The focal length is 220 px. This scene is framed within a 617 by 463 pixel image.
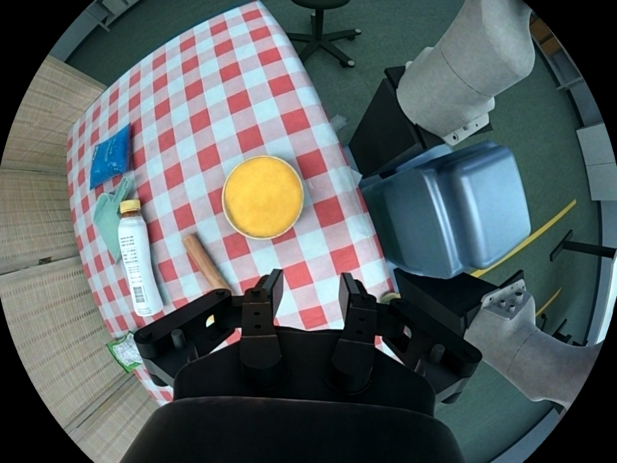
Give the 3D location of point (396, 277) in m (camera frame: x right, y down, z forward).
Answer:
(0.335, 0.176, 0.770)

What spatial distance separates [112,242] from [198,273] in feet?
0.82

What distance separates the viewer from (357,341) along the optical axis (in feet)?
0.21

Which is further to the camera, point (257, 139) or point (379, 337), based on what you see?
point (379, 337)

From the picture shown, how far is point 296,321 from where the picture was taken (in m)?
0.35

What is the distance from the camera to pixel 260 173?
0.29m

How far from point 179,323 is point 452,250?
0.47 metres

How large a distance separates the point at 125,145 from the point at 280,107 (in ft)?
1.10

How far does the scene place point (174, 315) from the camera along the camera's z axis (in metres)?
0.08

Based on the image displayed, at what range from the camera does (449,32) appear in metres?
0.14

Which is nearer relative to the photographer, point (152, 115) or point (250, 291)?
point (250, 291)

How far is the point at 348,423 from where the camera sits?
0.02 meters

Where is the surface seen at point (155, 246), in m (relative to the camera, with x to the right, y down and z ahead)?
(-0.296, 0.028, 0.348)

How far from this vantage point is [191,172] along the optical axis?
0.34m

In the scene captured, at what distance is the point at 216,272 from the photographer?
1.088ft

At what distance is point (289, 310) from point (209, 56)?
528mm

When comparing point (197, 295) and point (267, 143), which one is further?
point (197, 295)
